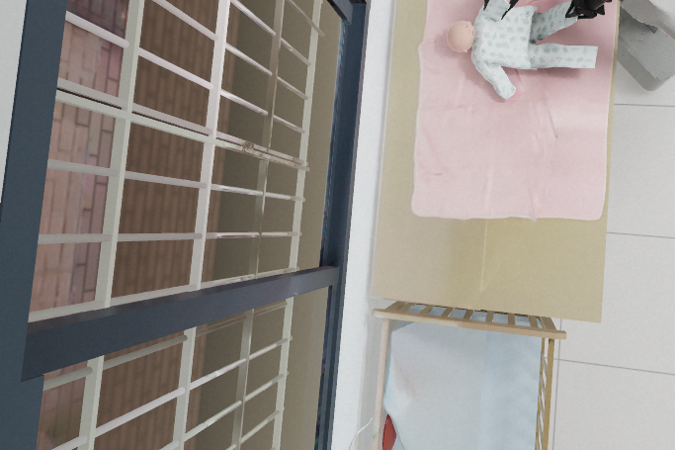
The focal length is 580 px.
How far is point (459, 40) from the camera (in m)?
2.006
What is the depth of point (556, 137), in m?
2.010
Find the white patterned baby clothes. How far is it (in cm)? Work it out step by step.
Location: (517, 24)
Edge pixels: (471, 56), (577, 18)
Size in the image = √((577 - 471)² + (56 - 18)²) = 113 px
Real size ≈ 36.2 cm
Distance = focal length × real size / size in the image = 580 × 36.2 / 113 = 185.8 cm
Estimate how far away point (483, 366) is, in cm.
225.2
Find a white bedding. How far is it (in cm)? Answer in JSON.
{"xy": [429, 378], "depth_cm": 219.6}
